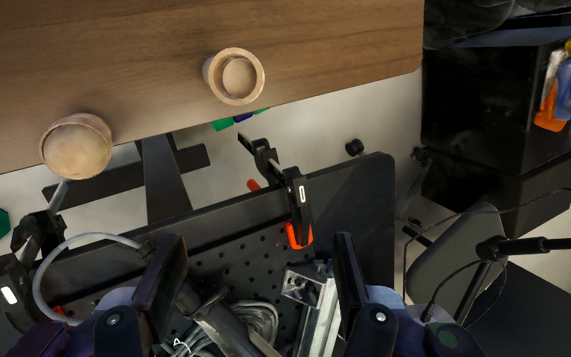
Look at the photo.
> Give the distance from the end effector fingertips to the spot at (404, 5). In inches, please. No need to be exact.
It's 14 in.
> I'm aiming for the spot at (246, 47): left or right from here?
For the spot at (246, 47), it's left.
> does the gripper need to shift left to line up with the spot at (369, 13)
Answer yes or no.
No.
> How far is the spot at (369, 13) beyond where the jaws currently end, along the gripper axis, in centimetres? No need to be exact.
Close to 30 cm.
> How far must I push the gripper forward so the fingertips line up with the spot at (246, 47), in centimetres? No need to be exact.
Approximately 23 cm.
